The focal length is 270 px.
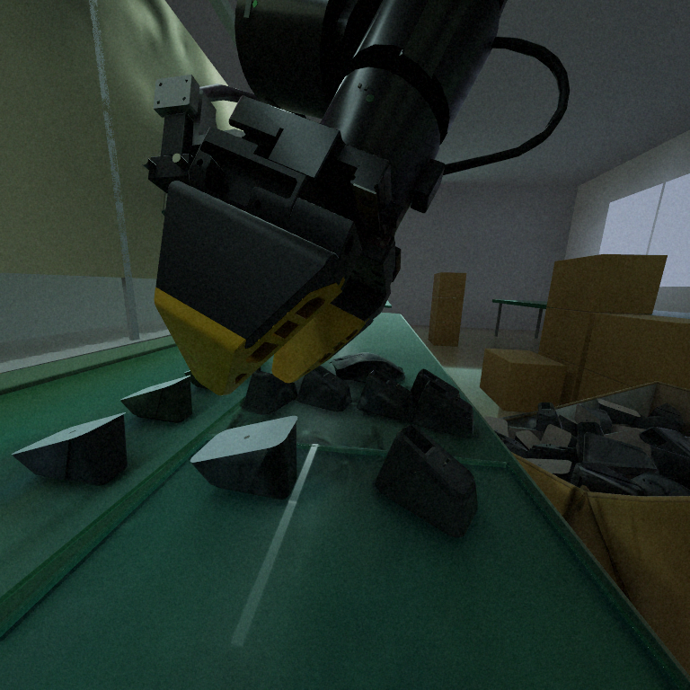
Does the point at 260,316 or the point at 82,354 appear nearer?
the point at 260,316

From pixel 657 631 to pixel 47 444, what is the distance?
0.53 m

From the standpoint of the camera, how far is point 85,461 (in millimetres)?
202

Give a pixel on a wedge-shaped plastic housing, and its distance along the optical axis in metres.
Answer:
[83,448], 0.199 metres

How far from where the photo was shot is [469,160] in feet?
0.43

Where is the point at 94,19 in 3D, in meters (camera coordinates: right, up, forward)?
(-0.522, 0.679, 0.573)

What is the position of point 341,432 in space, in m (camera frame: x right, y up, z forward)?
(-0.003, -0.090, 0.284)

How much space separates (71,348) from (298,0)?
775 mm

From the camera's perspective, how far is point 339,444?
10.34 inches

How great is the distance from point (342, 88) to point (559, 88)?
0.337 ft

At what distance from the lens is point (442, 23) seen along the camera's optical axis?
0.11 metres

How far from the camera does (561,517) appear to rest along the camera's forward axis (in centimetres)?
19.4

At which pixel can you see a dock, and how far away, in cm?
(445,493), 16.9 cm

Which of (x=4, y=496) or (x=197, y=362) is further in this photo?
(x=4, y=496)

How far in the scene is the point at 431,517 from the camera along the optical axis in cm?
17.3

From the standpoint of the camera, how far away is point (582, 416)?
1.870 ft

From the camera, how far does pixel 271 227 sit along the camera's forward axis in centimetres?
8.0

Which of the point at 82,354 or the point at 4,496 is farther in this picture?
the point at 82,354

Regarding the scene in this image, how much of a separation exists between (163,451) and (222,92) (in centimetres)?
28.5
